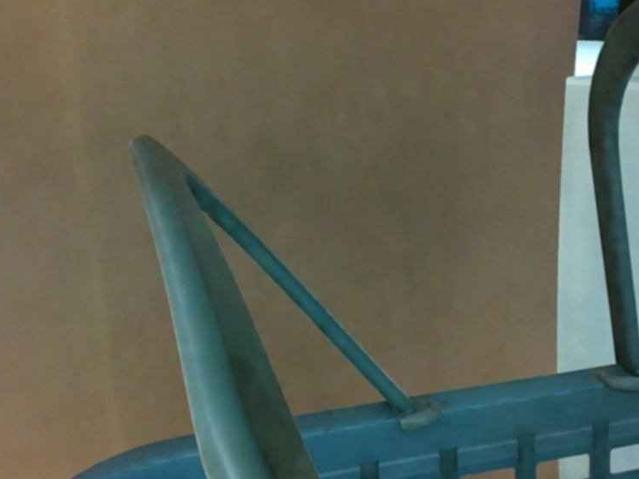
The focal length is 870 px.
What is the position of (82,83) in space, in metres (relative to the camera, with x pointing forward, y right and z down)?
(0.416, -0.113, -0.074)

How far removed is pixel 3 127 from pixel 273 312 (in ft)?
0.66

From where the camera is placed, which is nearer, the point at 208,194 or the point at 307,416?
the point at 208,194

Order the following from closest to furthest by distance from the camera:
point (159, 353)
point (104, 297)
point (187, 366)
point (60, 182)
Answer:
point (187, 366), point (60, 182), point (104, 297), point (159, 353)

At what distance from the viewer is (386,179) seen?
1.864 feet

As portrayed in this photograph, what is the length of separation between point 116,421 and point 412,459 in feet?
0.59

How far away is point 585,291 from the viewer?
0.71m

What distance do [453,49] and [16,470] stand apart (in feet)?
1.22

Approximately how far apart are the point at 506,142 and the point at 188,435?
14.77 inches

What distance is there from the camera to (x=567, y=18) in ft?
2.15

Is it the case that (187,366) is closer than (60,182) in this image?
Yes

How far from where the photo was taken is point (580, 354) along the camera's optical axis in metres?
0.72

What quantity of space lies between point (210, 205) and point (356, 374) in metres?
0.30

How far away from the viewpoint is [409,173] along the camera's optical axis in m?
0.58

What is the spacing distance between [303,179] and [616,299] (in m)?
0.21

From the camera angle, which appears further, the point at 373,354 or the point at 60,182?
the point at 373,354

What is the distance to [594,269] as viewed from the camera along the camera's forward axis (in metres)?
0.69

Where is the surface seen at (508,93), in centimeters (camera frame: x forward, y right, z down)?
(63.0, 13.5, -10.5)

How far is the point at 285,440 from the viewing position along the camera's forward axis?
105 millimetres

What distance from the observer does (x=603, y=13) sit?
2.227 feet

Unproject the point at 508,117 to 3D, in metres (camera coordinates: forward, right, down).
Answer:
(0.637, 0.137, -0.089)

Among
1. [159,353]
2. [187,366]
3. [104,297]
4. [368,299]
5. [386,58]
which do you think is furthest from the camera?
[368,299]

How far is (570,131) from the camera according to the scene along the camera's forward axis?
681 mm
